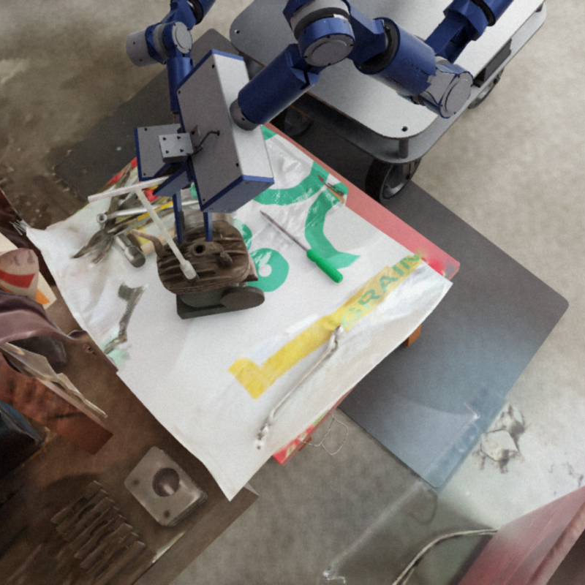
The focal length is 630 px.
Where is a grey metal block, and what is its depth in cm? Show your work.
Pixel: (167, 508)
Edges: (138, 462), (187, 513)
Size in the image = √((187 − 138)² + (513 − 462)²) = 71 px
True size ≈ 12.5 cm
Distance = focal length × true size ÷ size in the image = 630 × 12.5 ÷ 71 = 110.9 cm
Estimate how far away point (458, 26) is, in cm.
80.3
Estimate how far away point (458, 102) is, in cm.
80.7
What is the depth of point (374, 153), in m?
1.30
